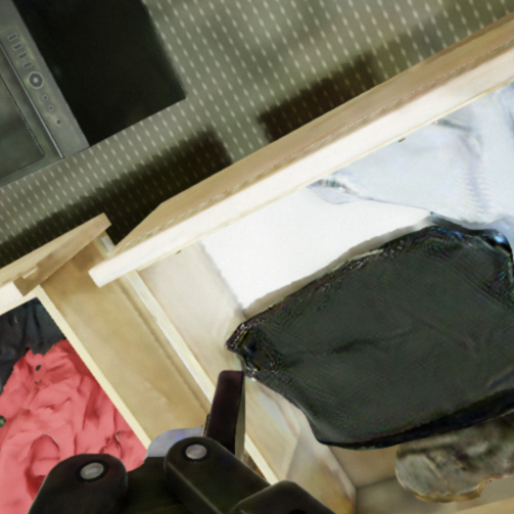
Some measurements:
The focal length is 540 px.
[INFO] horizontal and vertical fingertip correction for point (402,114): Right: 63 millimetres; up: 89 millimetres
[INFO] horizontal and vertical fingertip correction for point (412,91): Right: 80 millimetres; up: 111 millimetres
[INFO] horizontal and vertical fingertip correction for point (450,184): Right: 141 millimetres; up: 23 millimetres
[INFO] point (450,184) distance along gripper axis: 404 millimetres
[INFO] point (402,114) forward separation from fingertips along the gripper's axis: 279 millimetres
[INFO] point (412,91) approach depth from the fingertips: 320 millimetres
